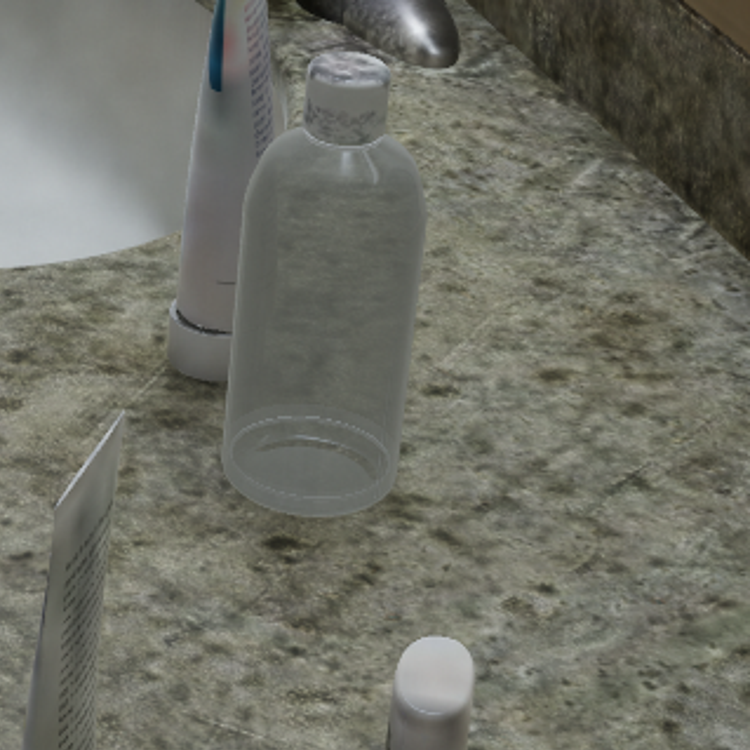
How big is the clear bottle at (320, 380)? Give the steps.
True size ≈ 13.6 cm
Edges: (309, 516), (340, 143)
Size in pixels = √((340 − 309)² + (516 − 143)²) = 374 px
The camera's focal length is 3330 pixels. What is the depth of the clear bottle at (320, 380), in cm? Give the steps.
Distance = focal length × true size / size in pixels = 3330 × 13.6 / 374 = 121.1 cm
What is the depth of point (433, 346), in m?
1.300
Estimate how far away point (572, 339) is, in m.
1.311
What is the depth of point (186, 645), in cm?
111.7
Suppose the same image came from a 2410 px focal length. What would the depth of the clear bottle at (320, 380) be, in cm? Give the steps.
Distance = focal length × true size / size in pixels = 2410 × 13.6 / 374 = 87.6 cm
